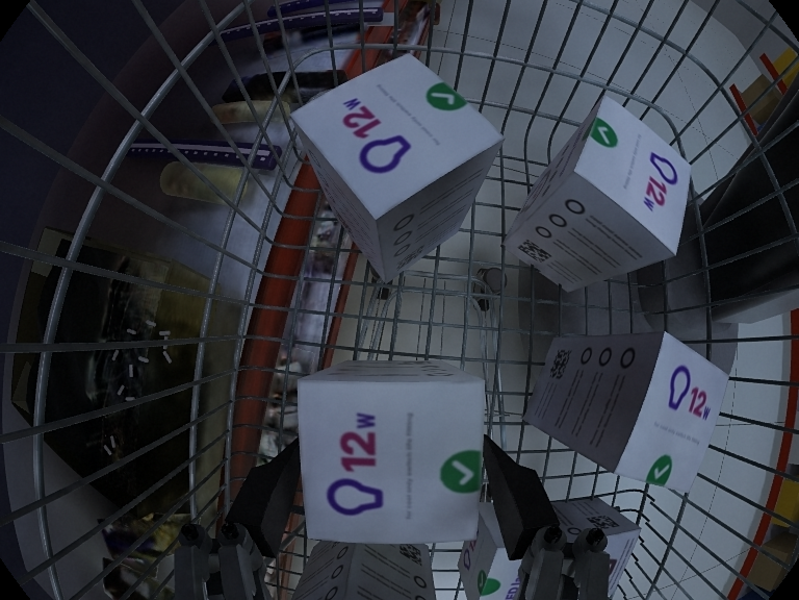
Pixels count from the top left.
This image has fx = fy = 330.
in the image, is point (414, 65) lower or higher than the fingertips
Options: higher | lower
higher
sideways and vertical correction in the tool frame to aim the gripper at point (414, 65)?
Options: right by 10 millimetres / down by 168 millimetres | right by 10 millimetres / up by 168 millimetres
right by 10 millimetres / up by 168 millimetres
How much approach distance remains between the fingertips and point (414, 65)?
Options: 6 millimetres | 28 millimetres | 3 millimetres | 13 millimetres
28 millimetres
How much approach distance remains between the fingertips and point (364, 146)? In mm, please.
8 millimetres
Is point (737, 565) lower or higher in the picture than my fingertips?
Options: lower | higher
lower
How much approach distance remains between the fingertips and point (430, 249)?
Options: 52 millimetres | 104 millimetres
104 millimetres
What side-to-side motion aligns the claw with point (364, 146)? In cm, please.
left by 1.1 centimetres
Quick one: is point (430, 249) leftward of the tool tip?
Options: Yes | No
No
